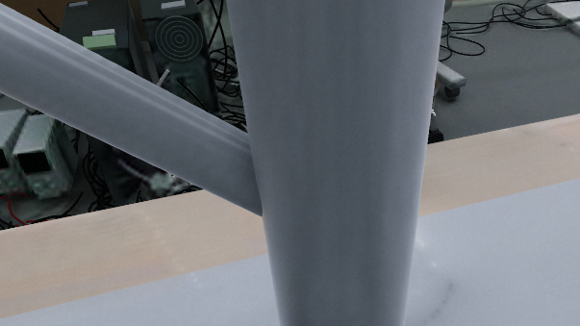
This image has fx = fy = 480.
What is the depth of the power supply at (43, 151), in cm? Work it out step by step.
True span ≈ 26.8 cm
Edges: (26, 117), (66, 197)
Span in pixels = √((66 - 26)² + (197 - 117)²) = 89 px
Depth = focal length × true span / span in pixels = 480 × 26.8 / 89 = 144.5 cm
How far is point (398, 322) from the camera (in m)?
0.07
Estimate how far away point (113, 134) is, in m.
0.05
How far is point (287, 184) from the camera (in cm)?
4.8
